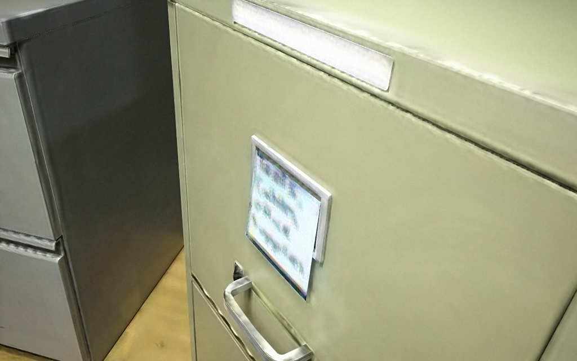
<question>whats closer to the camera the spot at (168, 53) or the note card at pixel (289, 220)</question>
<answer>note card at pixel (289, 220)</answer>
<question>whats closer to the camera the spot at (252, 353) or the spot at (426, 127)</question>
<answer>spot at (426, 127)</answer>
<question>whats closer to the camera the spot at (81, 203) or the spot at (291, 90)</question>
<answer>spot at (291, 90)</answer>
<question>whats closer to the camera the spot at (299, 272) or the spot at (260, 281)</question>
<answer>spot at (299, 272)</answer>
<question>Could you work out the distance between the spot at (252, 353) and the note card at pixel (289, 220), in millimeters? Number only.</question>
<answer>199</answer>
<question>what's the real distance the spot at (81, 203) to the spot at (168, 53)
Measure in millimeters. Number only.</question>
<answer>379</answer>
